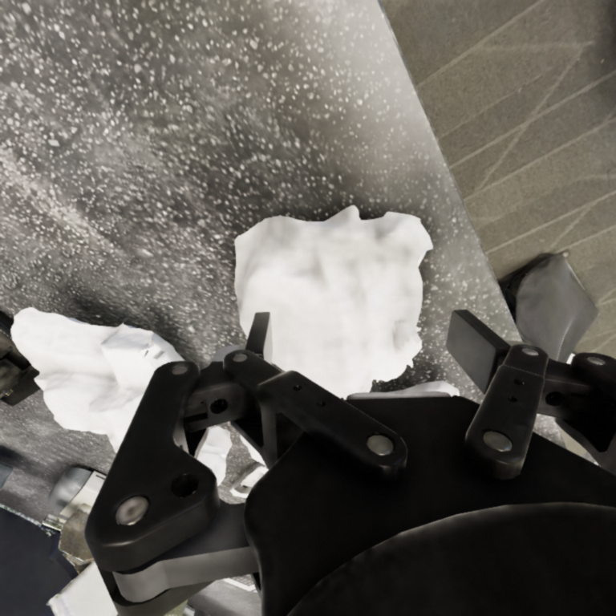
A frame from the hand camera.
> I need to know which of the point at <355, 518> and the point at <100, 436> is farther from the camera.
The point at <100, 436>
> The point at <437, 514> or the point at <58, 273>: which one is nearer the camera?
The point at <437, 514>
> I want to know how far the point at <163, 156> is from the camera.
About 184 mm
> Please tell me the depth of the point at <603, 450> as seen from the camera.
About 105 mm
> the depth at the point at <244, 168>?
About 183 mm
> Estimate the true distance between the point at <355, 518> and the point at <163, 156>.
About 193 mm
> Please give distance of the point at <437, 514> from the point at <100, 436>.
About 363 mm
